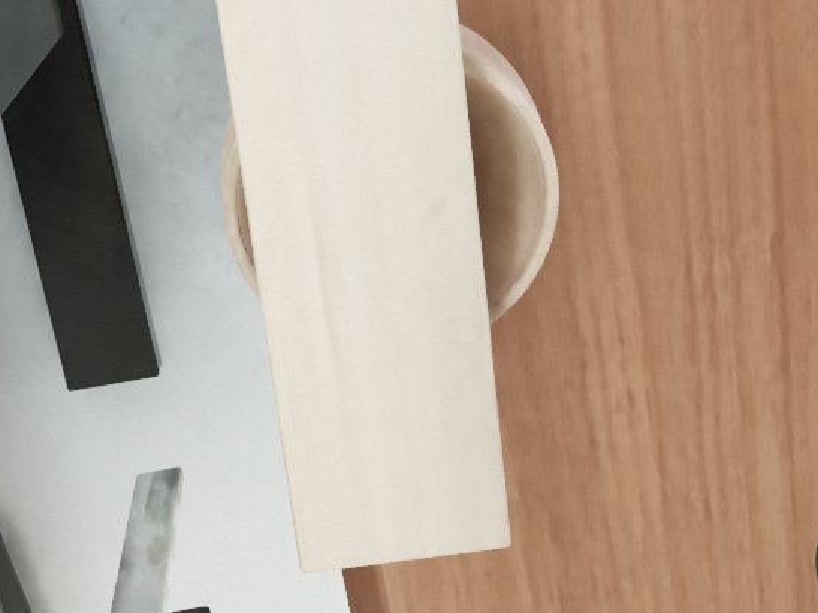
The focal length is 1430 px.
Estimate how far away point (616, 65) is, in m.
0.267
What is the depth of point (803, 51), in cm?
26.8
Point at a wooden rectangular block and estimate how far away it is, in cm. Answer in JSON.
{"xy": [319, 72], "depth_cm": 17.6}
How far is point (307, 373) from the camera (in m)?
0.187
